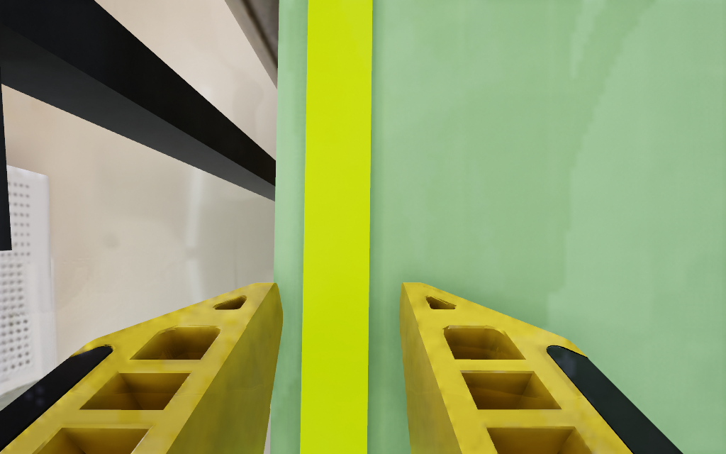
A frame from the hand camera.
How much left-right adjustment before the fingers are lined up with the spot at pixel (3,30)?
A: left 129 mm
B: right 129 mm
A
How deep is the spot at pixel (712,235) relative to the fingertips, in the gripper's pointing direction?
20 mm
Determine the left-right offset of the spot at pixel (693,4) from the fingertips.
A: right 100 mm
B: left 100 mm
A
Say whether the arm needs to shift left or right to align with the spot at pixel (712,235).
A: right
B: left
A
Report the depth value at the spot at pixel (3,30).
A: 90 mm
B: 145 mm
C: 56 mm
B
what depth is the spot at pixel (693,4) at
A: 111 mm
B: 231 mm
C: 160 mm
A
